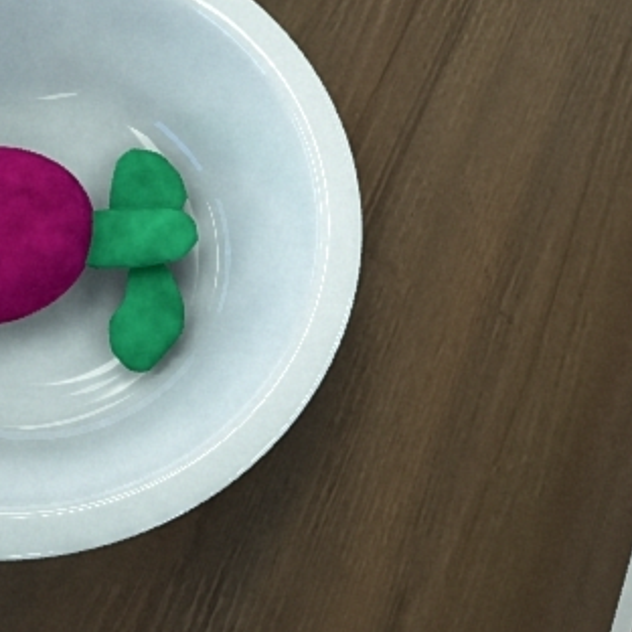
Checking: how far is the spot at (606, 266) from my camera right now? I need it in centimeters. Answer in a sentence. The distance from the camera to the spot at (606, 266) is 41.3 cm.
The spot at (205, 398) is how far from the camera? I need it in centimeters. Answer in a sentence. In camera coordinates, the spot at (205, 398) has a depth of 33.4 cm.
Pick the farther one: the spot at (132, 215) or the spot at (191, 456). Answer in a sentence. For the spot at (132, 215) versus the spot at (191, 456), the deeper object is the spot at (132, 215).
